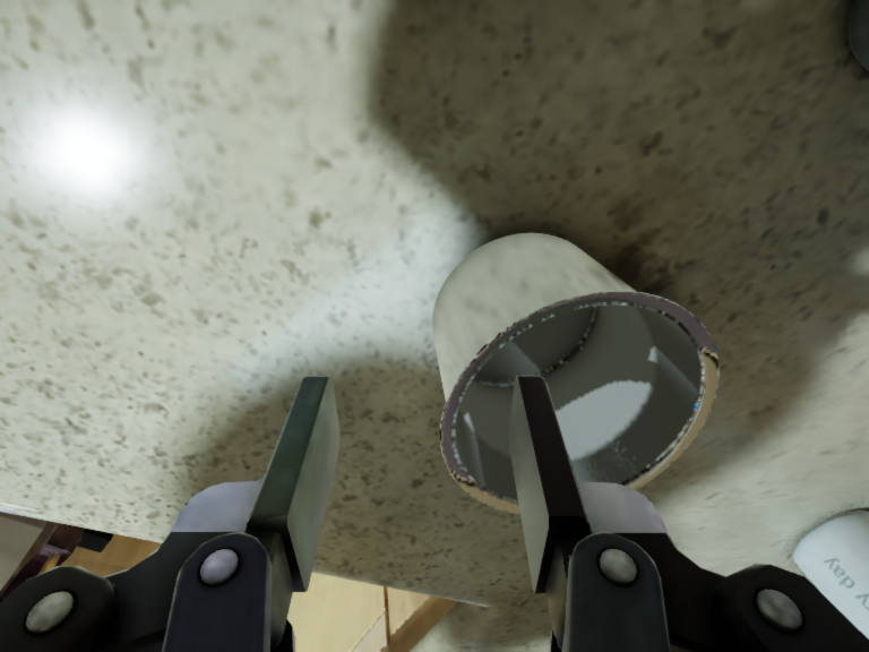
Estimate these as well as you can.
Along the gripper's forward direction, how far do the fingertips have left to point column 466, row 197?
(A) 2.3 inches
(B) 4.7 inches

B

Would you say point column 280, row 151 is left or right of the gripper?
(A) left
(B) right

A

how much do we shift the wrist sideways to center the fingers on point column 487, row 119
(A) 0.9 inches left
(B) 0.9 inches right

B

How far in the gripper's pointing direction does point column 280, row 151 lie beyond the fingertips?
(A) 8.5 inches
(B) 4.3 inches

B

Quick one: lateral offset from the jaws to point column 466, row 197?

0.6 inches right

